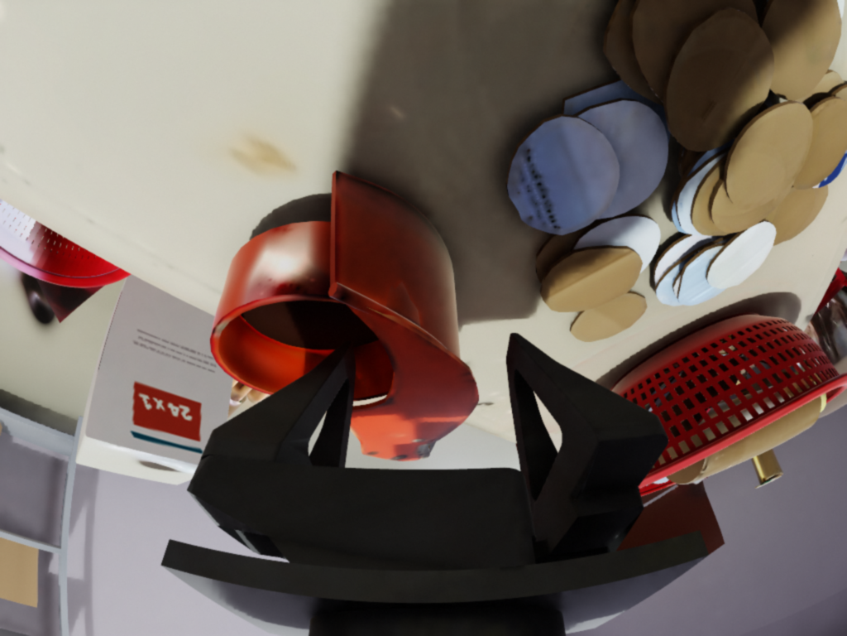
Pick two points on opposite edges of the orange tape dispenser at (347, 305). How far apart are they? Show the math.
Actual size ~ 8.7 cm
Edge pixels: (243, 245), (475, 379)
Apparent size = sqrt((475 - 243)**2 + (379 - 245)**2) = 268 px
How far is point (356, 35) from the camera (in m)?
0.09
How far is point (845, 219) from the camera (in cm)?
16.8
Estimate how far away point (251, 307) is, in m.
0.10
